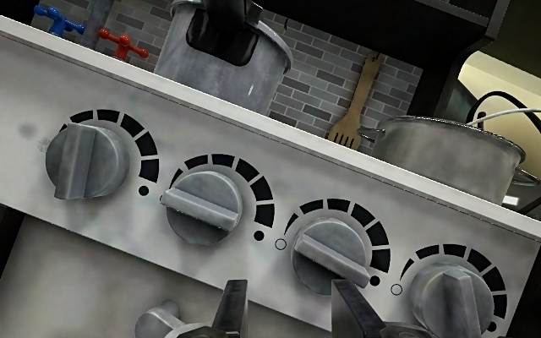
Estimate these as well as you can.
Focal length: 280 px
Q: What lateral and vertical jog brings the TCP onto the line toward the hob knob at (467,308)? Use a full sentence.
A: To face the hob knob at (467,308) head-on, the hand should translate 8.9 cm right and 1.8 cm down.
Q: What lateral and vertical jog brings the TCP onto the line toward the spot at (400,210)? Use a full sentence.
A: To face the spot at (400,210) head-on, the hand should translate 6.7 cm right and 2.7 cm up.
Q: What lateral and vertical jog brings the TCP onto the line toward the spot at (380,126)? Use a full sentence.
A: To face the spot at (380,126) head-on, the hand should translate 10.0 cm right and 9.6 cm up.
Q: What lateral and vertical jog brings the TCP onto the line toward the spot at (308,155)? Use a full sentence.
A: To face the spot at (308,155) head-on, the hand should translate 1.5 cm right and 5.9 cm up.
